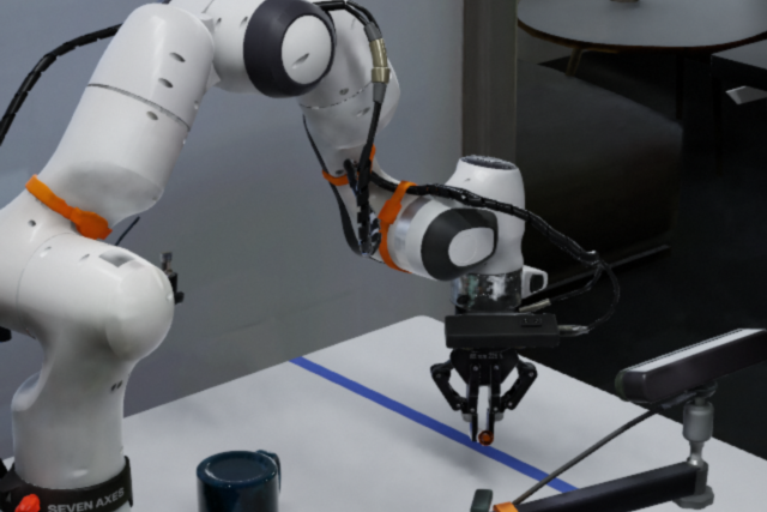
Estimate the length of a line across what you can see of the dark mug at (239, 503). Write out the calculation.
Actual span: about 9.7 cm
Opposite edges: (196, 503), (279, 503)
Span in pixels = 279 - 196 = 83 px
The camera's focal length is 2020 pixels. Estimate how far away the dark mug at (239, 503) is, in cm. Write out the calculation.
Depth = focal length * actual span / span in pixels = 2020 * 9.7 / 83 = 236.1 cm
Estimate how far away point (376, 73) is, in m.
2.062
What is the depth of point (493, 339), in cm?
237.4
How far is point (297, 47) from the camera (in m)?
2.000
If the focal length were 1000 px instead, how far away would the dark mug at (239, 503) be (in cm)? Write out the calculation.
Depth = focal length * actual span / span in pixels = 1000 * 9.7 / 83 = 116.9 cm
